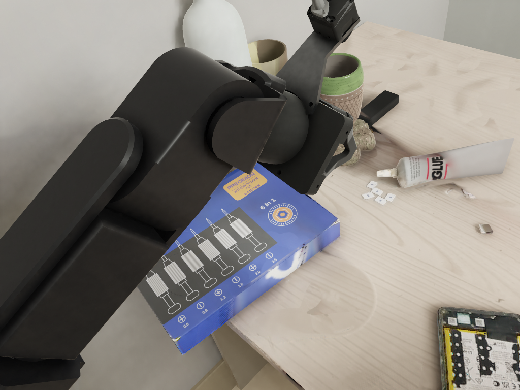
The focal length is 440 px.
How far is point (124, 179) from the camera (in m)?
0.244
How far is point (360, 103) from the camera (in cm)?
53.9
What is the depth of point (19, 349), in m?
0.257
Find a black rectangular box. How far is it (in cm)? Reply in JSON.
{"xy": [379, 108], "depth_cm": 62.6}
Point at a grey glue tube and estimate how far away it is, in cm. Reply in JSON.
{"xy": [451, 167], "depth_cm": 50.8}
